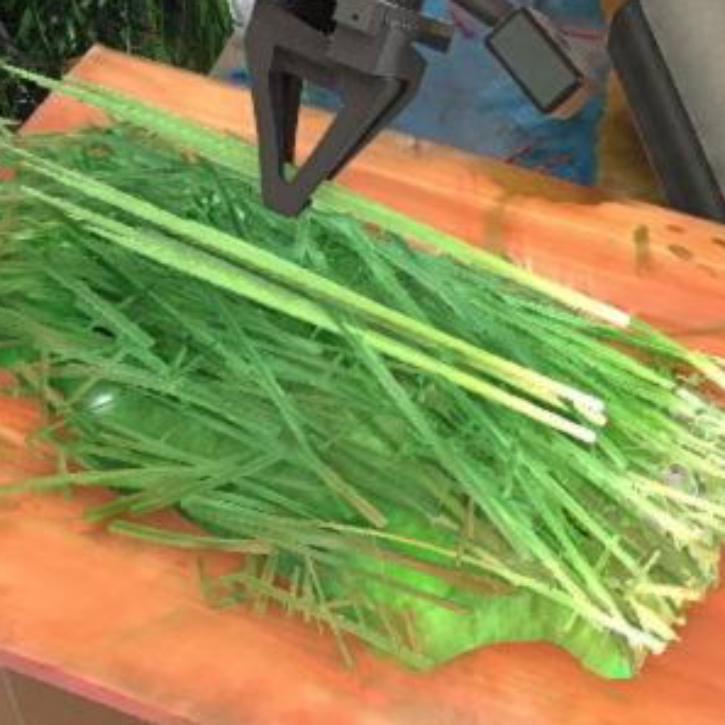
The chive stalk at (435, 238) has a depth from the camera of 0.641 metres.
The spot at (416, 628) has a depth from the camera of 0.633 metres.
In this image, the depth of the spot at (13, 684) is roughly 0.722 metres.
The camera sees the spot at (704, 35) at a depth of 1.105 metres.
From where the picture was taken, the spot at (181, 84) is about 0.902 metres away.
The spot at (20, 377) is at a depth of 0.747 metres.
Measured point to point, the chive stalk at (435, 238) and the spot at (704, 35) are 0.547 metres apart.
